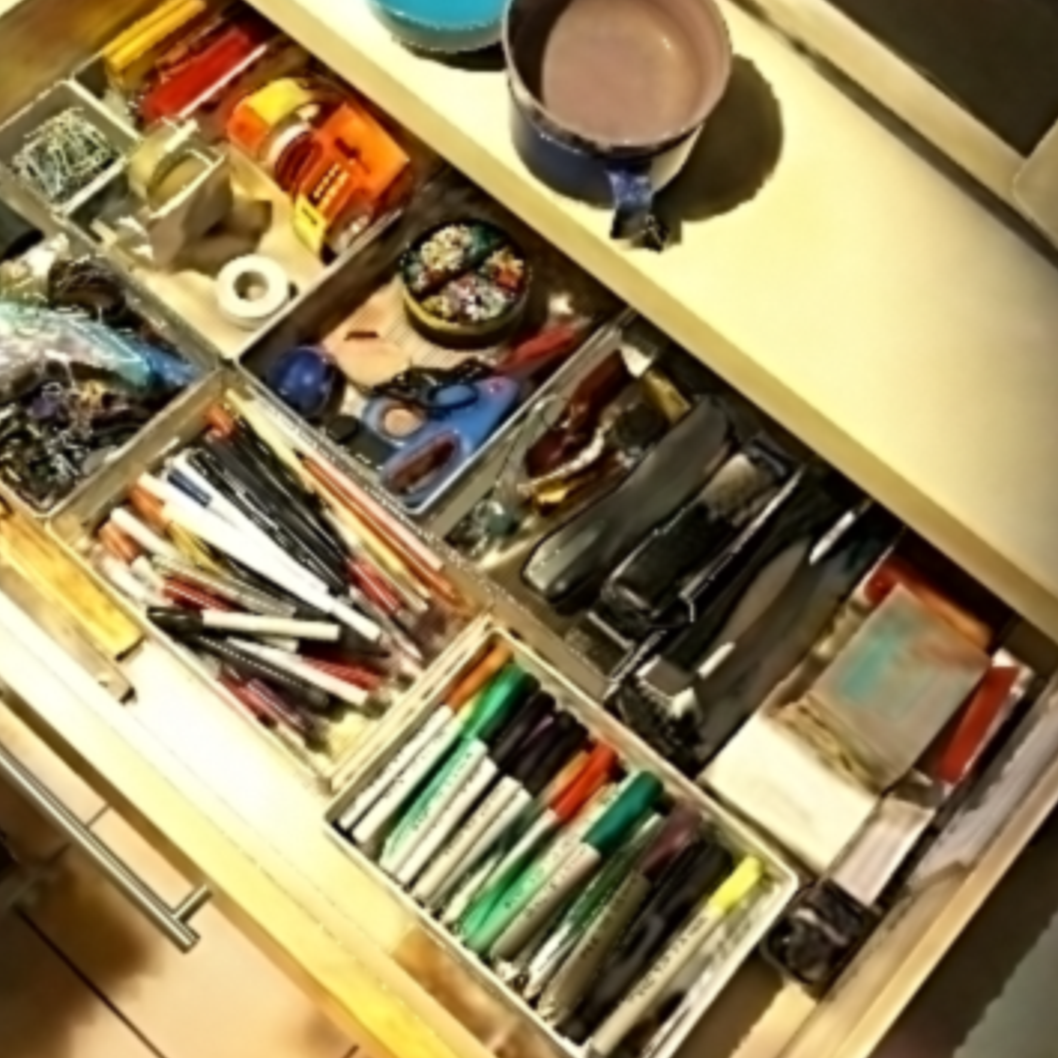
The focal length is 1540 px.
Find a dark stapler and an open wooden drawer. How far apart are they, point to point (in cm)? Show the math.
Dark stapler: pixel (560, 557), depth: about 92.9 cm
Open wooden drawer: pixel (267, 859), depth: about 74.9 cm
Gap in the image plane: about 20.9 cm
Depth gap = 92.9 - 74.9 = 18.0 cm
Straight-line distance = sqrt(gap in the image plane^2 + depth gap^2) = sqrt(20.9^2 + 18.0^2) = 27.6 cm
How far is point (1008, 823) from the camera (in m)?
0.78
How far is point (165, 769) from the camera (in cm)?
76.2
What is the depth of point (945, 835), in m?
0.86
